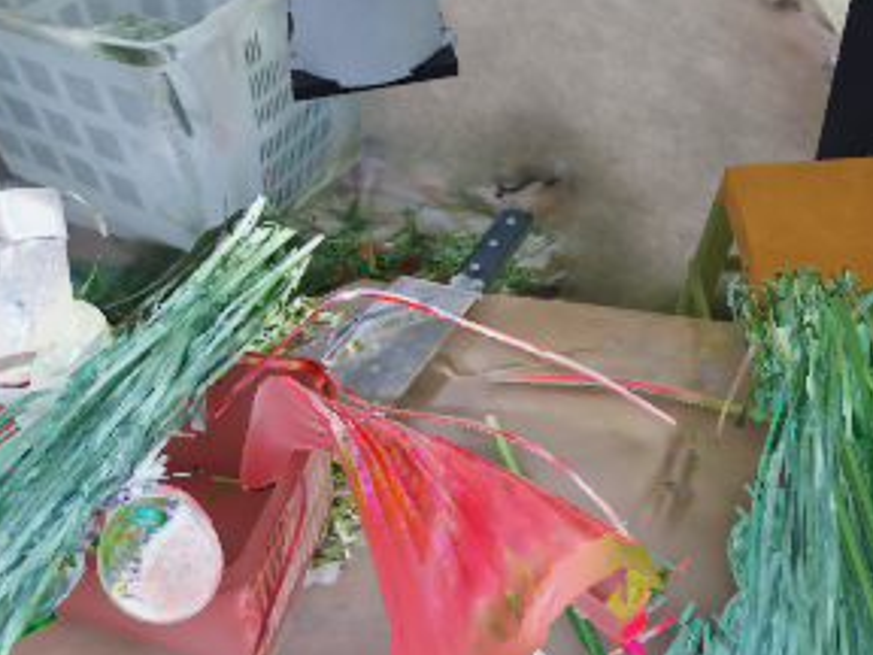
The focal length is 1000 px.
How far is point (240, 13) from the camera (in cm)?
125.1
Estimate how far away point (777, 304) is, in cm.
61.8
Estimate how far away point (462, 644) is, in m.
0.304
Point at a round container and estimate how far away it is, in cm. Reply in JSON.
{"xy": [165, 547], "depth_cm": 43.5}
